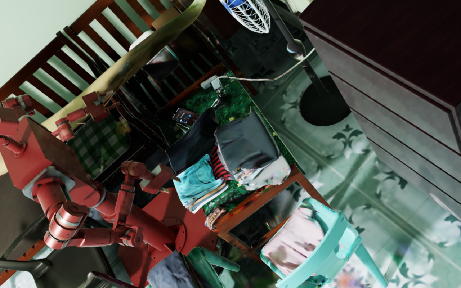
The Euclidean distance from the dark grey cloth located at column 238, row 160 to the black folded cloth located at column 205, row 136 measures 1 foot.
